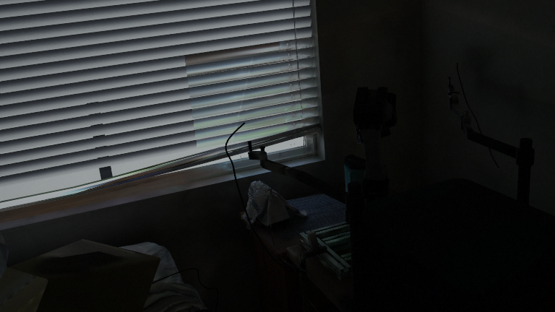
distance camera the window blinds seen at [160, 39] Answer: about 2.28m
camera to the point at [212, 12] distance pls Answer: about 2.32m
Determine whether the point at [400, 254] is located at a distance greater than 2m from the camera. Answer: nope
Give me the direct distance from the window blinds seen at [160, 39] to the point at [237, 13]. Answer: about 0.32m
What's the 3D distance the point at [355, 2] to the point at [214, 38]? Answer: about 0.61m
Camera-to-point at [402, 32] range? Answer: about 2.60m
